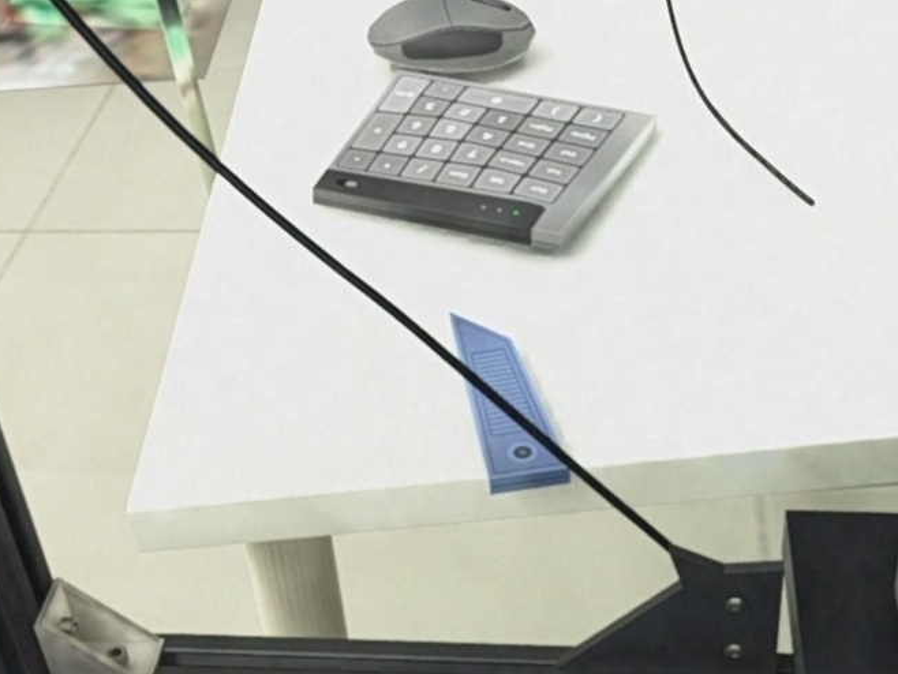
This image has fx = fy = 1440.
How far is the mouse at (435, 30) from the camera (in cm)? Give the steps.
True size ≈ 9.4 cm
Edges: (367, 30), (536, 30)
Size in the image = 536 − 367 = 169 px
Distance from the camera = focal length × true size ÷ size in the image = 1440 × 9.4 ÷ 169 = 80.1 cm
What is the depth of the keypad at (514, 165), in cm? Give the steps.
True size ≈ 13.9 cm
Edges: (349, 137), (613, 183)
Size in the image = √((613 − 349)² + (183 − 137)²) = 268 px
Distance from the camera = focal length × true size ÷ size in the image = 1440 × 13.9 ÷ 268 = 74.7 cm
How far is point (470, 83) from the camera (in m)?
0.761
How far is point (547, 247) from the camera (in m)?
0.650
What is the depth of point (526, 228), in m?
0.650
